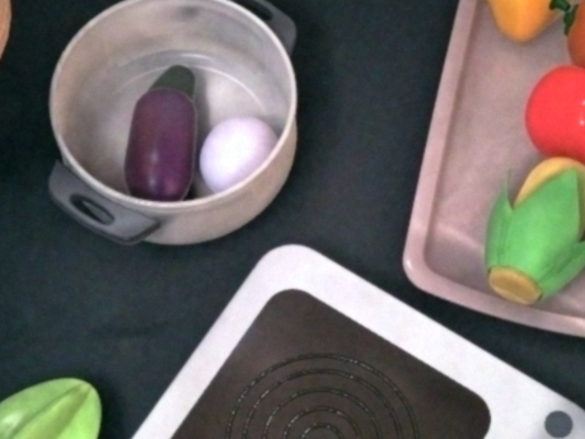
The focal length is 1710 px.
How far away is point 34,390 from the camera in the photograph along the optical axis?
75.1 cm

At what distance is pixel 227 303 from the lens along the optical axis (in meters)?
0.800

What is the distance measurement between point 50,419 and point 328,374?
12.2cm

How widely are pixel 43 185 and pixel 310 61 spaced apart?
14.6 centimetres

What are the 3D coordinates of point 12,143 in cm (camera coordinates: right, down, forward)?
(-13.7, -3.7, 83.7)

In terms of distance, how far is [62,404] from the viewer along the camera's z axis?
73.6 centimetres

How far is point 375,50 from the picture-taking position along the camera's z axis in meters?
0.857

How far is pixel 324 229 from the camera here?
81.6cm

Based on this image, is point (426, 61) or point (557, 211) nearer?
point (557, 211)

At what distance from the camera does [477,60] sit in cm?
84.8

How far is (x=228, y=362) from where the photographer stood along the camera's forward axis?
2.465 ft

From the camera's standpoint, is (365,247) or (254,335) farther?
(365,247)

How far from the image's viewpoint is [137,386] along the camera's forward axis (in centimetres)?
78.3

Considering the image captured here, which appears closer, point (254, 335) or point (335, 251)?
point (254, 335)

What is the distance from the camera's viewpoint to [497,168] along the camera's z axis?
2.704 feet

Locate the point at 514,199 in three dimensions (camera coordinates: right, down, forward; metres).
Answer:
(0.106, -0.010, 0.817)

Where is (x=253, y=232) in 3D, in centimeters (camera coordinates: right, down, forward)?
(-1.9, 0.6, 81.5)

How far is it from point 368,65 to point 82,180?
163mm

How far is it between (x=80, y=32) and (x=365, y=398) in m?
0.219

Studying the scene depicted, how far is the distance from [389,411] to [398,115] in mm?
168

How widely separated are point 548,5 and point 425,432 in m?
0.226
